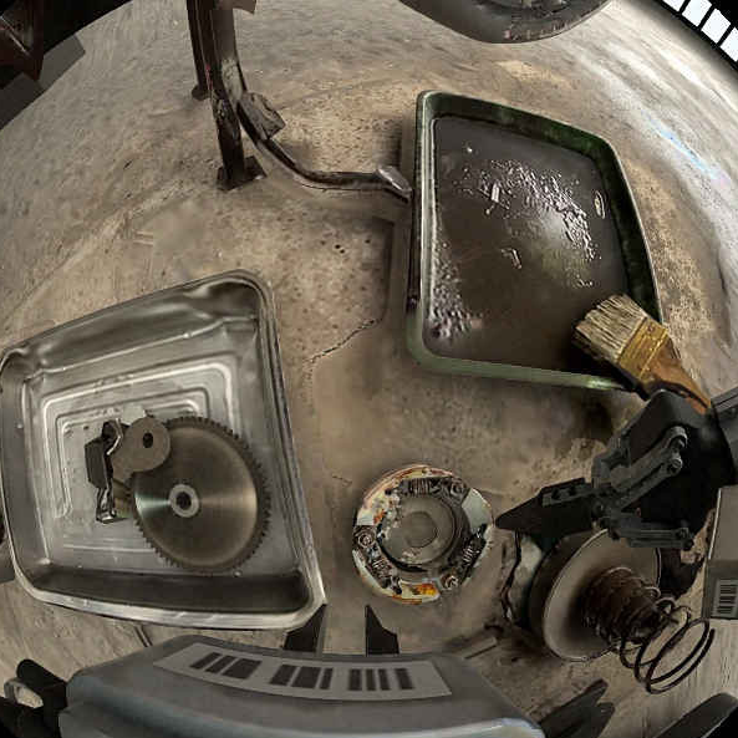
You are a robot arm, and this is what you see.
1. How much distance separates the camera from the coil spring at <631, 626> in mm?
It's roughly 127 mm from the lens.
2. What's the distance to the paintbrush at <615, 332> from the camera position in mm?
228 mm, roughly.
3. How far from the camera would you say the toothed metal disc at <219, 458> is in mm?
I'd estimate 227 mm.
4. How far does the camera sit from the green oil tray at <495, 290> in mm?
Roughly 258 mm from the viewpoint.
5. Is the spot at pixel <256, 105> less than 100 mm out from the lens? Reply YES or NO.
NO
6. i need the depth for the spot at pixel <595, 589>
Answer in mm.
It's 186 mm away.
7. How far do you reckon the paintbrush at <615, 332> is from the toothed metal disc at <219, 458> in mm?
~316 mm
